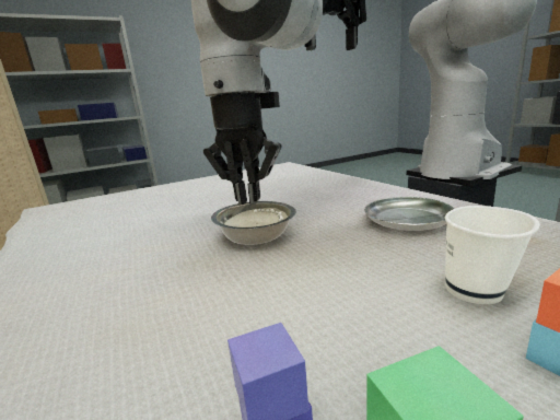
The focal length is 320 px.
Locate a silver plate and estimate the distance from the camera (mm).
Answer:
(391,214), 554 mm

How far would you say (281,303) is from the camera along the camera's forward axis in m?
0.34

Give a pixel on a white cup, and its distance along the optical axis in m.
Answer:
(485, 235), 0.268 m

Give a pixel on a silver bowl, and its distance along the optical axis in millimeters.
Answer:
(222, 214), 530 millimeters

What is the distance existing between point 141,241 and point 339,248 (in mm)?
333

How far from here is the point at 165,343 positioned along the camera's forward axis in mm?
290

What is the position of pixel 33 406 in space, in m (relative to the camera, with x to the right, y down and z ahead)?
(-0.186, 0.148, 0.238)

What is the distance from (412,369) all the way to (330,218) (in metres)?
0.40

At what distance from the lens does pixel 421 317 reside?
295mm

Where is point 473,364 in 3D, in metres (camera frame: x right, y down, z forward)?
(0.147, 0.118, 0.240)

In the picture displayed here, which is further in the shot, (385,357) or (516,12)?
(516,12)

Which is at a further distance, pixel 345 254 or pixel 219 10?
pixel 345 254

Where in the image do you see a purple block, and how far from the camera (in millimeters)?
[258, 369], 162 millimeters

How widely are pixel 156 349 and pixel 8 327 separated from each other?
185 mm

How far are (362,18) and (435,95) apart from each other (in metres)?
0.26

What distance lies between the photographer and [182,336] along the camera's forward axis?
0.30 metres

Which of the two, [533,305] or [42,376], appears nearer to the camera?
[42,376]

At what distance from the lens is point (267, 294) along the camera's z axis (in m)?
0.35

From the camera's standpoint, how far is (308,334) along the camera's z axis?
0.941ft

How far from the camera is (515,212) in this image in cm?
31.1

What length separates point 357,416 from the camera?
209 mm
